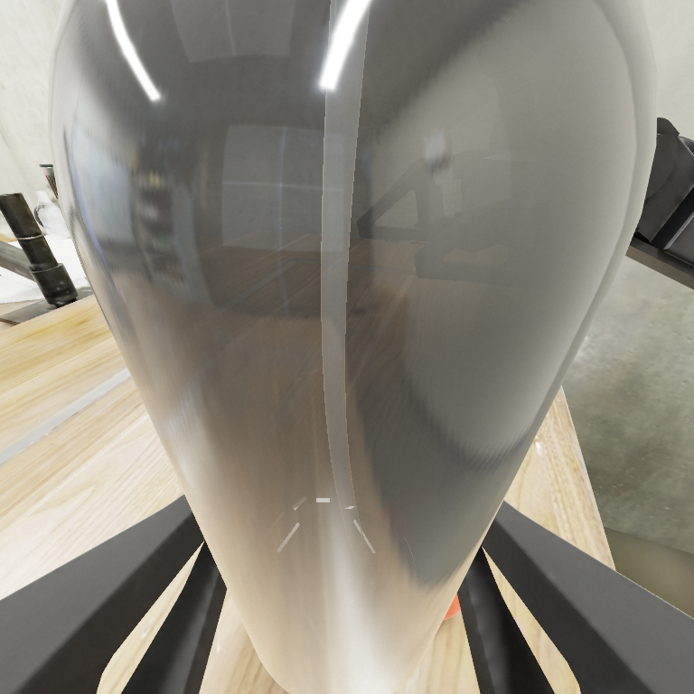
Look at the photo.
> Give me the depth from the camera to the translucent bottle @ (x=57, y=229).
1043 mm
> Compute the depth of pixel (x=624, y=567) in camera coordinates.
985 mm
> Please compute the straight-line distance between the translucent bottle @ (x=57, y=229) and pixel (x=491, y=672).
1438 mm
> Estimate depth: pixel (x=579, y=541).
218 mm
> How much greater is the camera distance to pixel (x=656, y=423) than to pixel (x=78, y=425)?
544 mm
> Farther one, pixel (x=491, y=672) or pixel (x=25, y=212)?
pixel (x=25, y=212)
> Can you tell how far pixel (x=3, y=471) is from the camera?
269 mm
